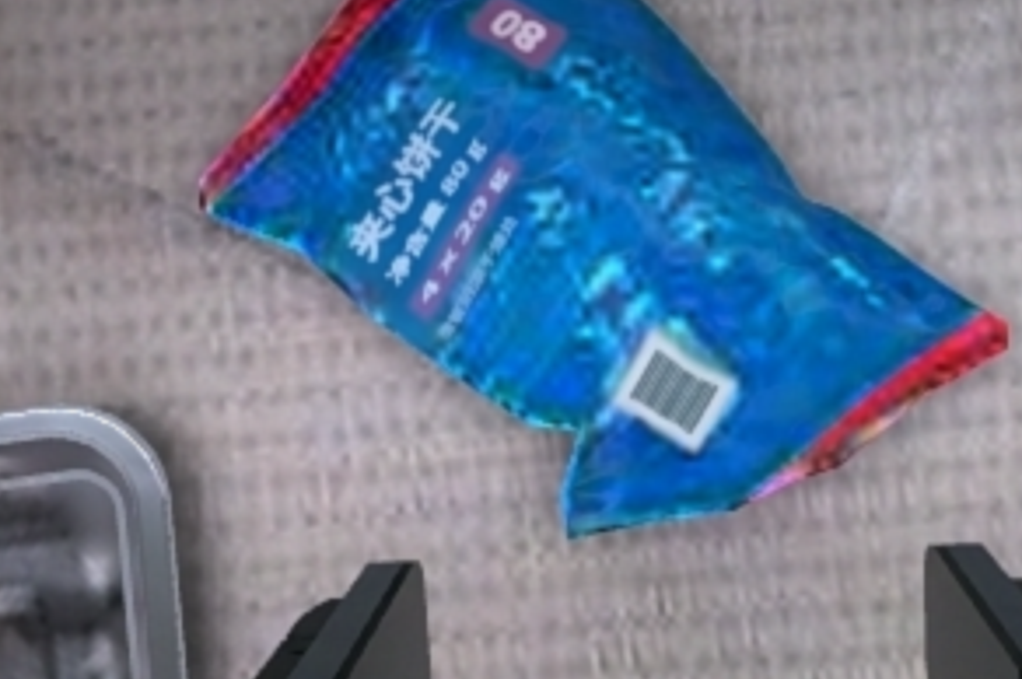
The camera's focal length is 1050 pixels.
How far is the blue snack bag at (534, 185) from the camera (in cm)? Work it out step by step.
Actual size ≈ 17.9 cm
Opposite edges: (338, 10), (843, 461)
Apparent size = sqrt((843 - 338)^2 + (461 - 10)^2) = 677 px
Depth = focal length * actual size / apparent size = 1050 * 17.9 / 677 = 27.8 cm
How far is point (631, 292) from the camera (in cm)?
26.2
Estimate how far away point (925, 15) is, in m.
0.288
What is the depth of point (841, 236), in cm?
27.5
